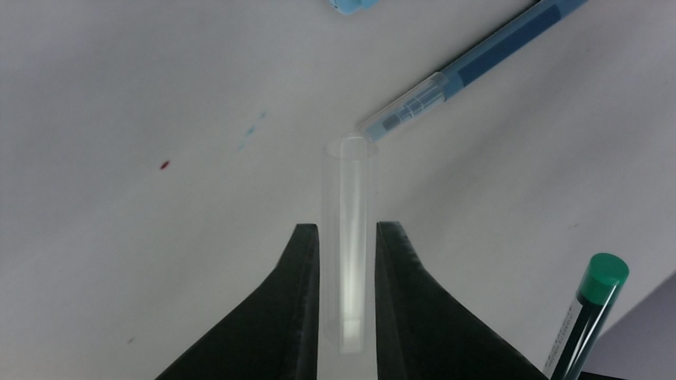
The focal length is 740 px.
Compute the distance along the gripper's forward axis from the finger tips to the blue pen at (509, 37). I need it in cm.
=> 14.4
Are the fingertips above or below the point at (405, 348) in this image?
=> above
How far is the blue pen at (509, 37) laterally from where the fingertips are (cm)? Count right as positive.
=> 6.6
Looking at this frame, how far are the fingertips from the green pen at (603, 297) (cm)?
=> 8.4
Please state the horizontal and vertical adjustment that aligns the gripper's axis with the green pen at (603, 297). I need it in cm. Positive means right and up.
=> 7.3, -2.2
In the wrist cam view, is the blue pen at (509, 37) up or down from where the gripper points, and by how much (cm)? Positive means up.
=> 3.7
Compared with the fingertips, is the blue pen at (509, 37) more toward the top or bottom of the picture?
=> top
